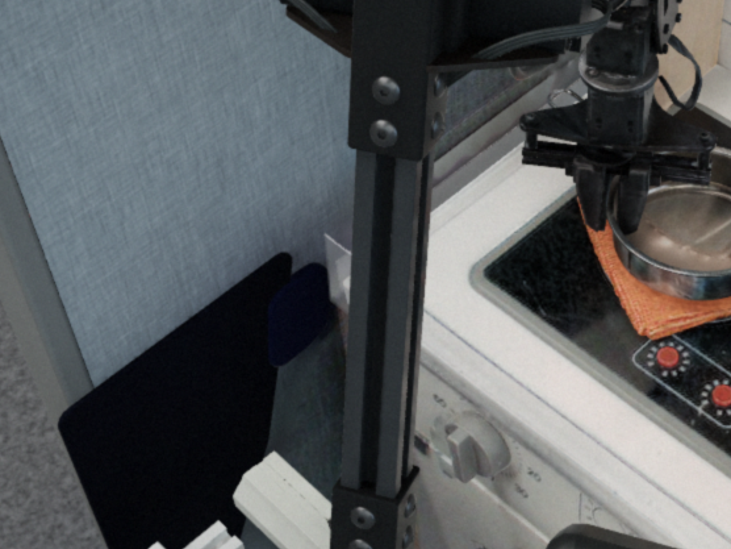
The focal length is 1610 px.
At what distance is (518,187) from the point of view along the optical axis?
93.9 centimetres

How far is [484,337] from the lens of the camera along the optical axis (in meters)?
0.869

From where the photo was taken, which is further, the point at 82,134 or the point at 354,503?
the point at 82,134

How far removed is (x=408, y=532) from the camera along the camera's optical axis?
0.569 meters

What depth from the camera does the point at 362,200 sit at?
1.659 ft

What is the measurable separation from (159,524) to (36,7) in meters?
0.408

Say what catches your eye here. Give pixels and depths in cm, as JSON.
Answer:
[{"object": "oven knob", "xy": [483, 456], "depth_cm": 88.3}]

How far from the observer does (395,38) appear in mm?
474

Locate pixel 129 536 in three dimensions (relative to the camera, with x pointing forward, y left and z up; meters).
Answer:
(1.029, 0.149, -0.166)

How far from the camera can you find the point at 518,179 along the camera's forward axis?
3.093 ft

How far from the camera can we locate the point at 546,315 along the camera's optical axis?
34.22 inches

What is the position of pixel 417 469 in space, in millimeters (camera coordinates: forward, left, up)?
(570, -18, -69)

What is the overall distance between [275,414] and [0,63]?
1.291 ft

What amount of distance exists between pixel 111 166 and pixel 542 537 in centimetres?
31.9

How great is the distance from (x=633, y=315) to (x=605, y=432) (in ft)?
0.238

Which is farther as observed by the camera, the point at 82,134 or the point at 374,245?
the point at 82,134

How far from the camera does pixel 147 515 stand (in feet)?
3.381

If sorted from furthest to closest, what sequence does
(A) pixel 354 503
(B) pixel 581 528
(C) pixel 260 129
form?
(C) pixel 260 129 → (A) pixel 354 503 → (B) pixel 581 528
